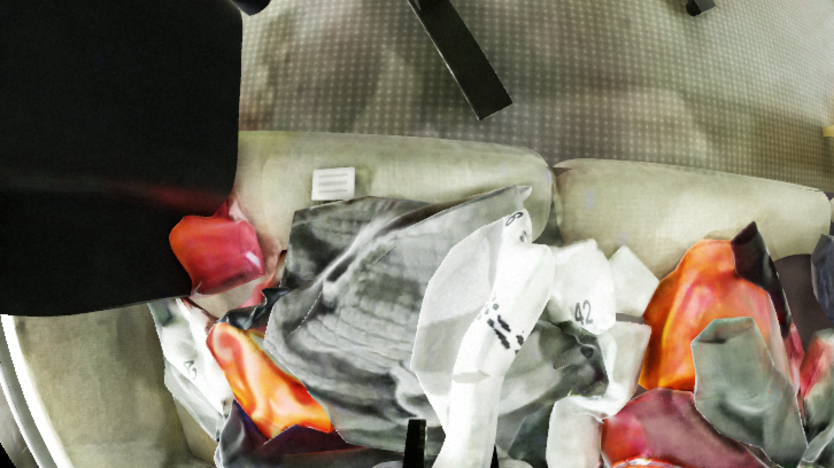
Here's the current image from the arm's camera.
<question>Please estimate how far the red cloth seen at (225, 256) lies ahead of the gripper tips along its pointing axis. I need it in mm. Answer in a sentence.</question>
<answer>Along the gripper's pointing direction, the red cloth seen at (225, 256) lies ahead of the fingertips by 193 mm.</answer>
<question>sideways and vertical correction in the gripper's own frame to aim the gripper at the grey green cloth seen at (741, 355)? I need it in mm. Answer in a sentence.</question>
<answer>The sideways and vertical offset from the gripper's axis to the grey green cloth seen at (741, 355) is 223 mm to the right and 21 mm down.</answer>
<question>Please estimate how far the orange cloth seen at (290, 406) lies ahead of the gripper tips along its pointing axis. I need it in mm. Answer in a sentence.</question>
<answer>Along the gripper's pointing direction, the orange cloth seen at (290, 406) lies ahead of the fingertips by 108 mm.</answer>
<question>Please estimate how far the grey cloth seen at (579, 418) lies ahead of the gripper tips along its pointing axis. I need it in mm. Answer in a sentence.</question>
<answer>Along the gripper's pointing direction, the grey cloth seen at (579, 418) lies ahead of the fingertips by 165 mm.</answer>
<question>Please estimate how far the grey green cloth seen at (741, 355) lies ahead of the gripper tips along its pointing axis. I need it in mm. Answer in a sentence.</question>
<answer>Along the gripper's pointing direction, the grey green cloth seen at (741, 355) lies ahead of the fingertips by 51 mm.</answer>
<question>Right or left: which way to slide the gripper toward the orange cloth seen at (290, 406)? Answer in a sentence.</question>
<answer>The lateral correction needed for the orange cloth seen at (290, 406) is to the left.</answer>
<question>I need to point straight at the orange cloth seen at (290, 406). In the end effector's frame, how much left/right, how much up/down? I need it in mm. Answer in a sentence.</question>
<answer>The sideways and vertical offset from the gripper's axis to the orange cloth seen at (290, 406) is 127 mm to the left and 75 mm down.</answer>
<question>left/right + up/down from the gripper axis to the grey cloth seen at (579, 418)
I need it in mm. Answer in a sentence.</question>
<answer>To line the gripper up with the grey cloth seen at (579, 418) in its own frame, it should move 139 mm to the right and 132 mm down.</answer>
